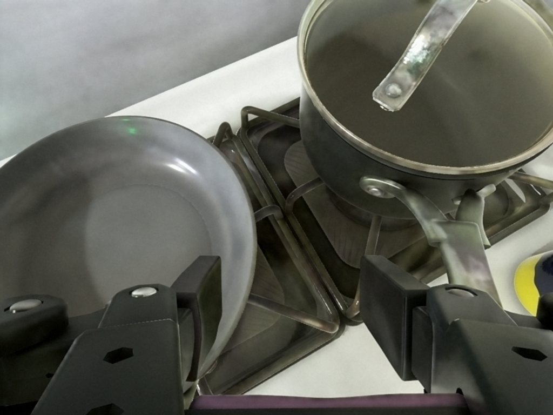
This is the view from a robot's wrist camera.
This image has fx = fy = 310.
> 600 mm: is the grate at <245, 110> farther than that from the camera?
nope
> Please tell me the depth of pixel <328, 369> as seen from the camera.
247 mm
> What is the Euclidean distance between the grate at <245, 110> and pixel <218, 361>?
224 mm
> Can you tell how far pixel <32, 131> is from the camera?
335 mm
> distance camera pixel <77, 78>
311 mm
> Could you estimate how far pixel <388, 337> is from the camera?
80 mm
